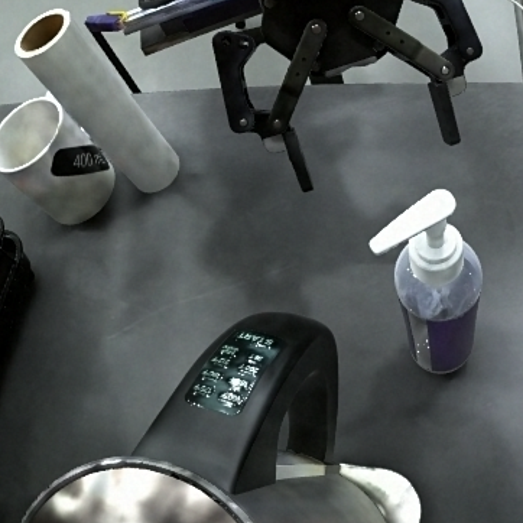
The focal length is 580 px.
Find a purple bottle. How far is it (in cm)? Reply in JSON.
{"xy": [435, 311], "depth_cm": 28.2}
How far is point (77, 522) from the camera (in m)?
0.179
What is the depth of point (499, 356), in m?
0.393
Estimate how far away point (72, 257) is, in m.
0.547
